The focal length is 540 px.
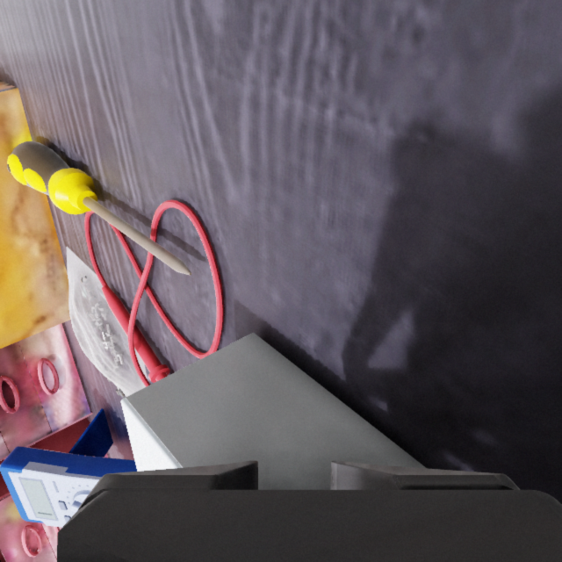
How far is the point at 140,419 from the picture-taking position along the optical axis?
0.183 metres

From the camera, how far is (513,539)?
0.219 ft

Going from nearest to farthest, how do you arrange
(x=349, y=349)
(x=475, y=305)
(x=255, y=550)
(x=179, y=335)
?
1. (x=255, y=550)
2. (x=475, y=305)
3. (x=349, y=349)
4. (x=179, y=335)

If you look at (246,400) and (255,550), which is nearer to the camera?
(255,550)

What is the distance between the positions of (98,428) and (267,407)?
1.264 feet

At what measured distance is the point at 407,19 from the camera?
118 millimetres

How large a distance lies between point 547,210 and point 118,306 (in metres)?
0.289

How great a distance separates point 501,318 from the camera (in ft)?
0.418

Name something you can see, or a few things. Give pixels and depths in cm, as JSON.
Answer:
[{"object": "yellow screwdriver", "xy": [30, 171], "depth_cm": 33.3}]

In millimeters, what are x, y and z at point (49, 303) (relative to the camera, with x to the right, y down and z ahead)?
(-190, 18, 446)

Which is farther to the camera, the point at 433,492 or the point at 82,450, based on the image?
the point at 82,450

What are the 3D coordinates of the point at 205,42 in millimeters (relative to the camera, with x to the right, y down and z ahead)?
(-25, -79, 180)

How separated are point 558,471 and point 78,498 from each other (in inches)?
16.14

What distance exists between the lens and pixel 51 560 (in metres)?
0.594

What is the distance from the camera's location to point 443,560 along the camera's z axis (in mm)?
64

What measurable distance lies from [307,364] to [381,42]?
117 mm

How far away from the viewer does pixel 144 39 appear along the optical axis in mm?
211

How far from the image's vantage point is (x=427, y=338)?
5.87 inches
